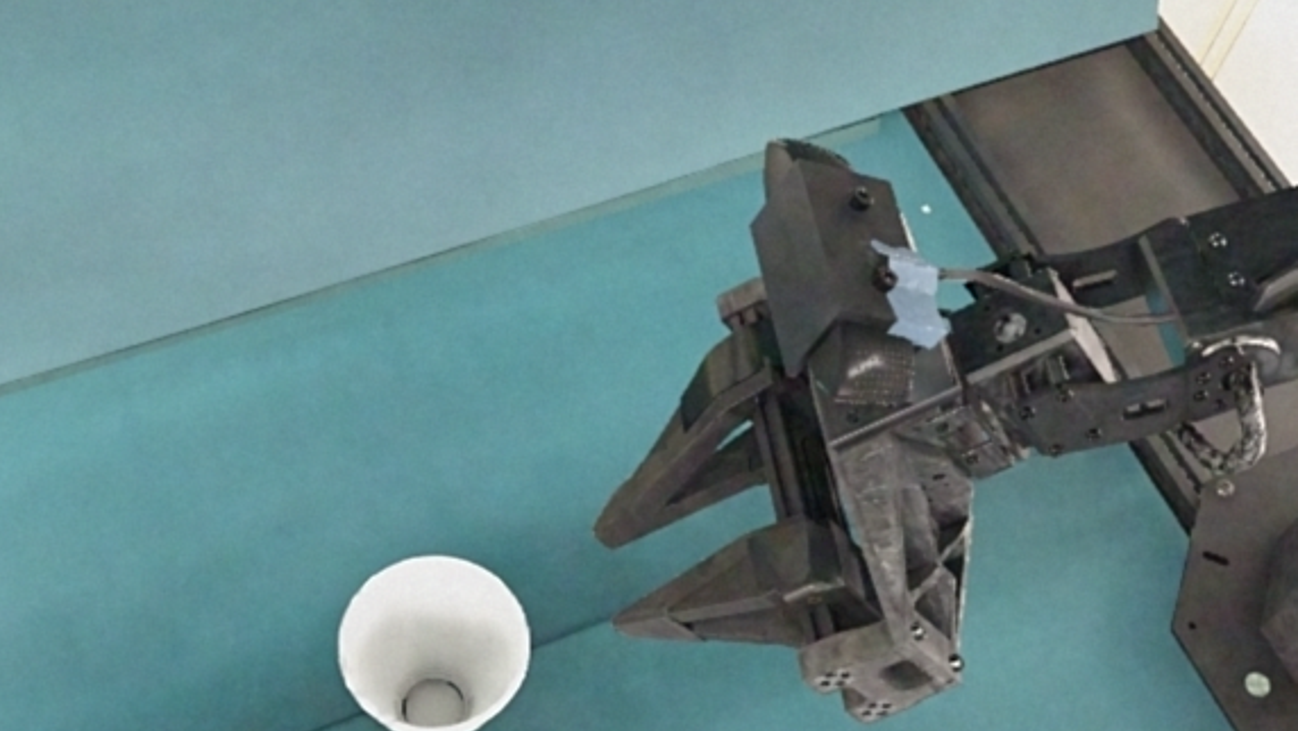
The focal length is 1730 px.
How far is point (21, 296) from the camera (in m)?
0.842
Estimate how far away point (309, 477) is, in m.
0.863
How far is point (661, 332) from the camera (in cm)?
92.4
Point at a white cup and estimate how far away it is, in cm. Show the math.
Location: (405, 636)
Endpoints: (368, 710), (498, 580)
Span in pixels = √((498 − 368)² + (710 − 580)²) = 184 px
Real span ≈ 8.0 cm
Distance from the camera = focal length × real span ÷ span in pixels = 1730 × 8.0 ÷ 184 = 75.2 cm
